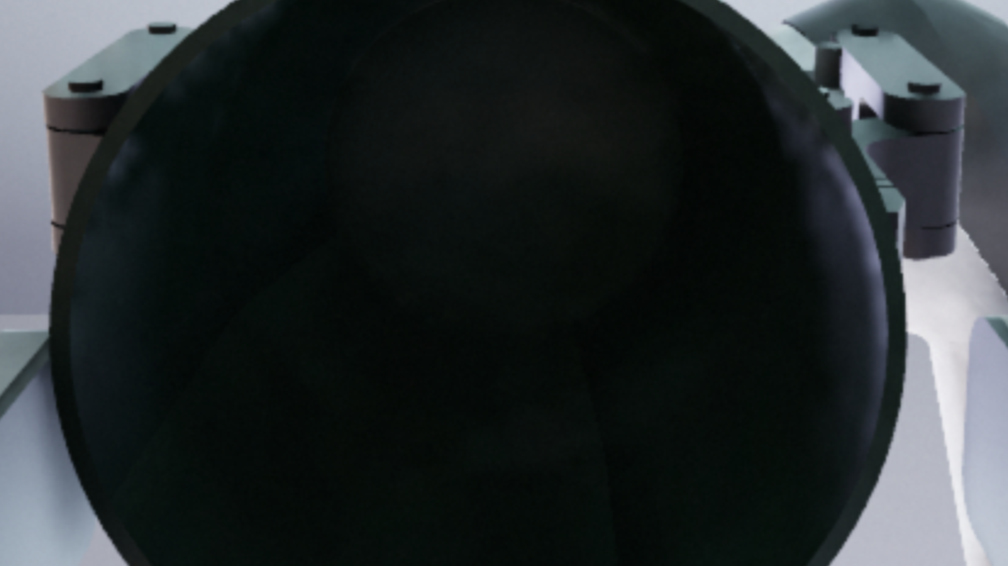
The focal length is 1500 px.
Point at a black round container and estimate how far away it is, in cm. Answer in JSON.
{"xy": [543, 430], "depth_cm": 19.0}
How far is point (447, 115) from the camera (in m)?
0.197
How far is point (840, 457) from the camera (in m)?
0.143
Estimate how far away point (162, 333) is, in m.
0.157
